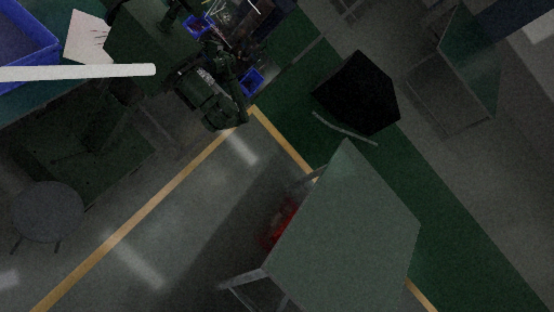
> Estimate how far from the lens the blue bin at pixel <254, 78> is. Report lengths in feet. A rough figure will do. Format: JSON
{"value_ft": 8}
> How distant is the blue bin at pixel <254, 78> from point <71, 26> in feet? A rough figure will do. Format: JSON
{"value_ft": 4}
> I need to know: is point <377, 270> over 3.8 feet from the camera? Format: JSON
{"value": true}
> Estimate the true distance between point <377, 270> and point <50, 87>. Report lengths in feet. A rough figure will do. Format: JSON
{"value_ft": 7}
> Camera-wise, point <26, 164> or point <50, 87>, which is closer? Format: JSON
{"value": "point <50, 87>"}
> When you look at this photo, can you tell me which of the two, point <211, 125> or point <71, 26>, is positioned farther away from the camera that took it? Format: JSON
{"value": "point <71, 26>"}
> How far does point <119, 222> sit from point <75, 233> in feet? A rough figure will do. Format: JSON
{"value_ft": 1}
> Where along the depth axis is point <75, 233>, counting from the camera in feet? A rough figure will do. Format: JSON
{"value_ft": 7}
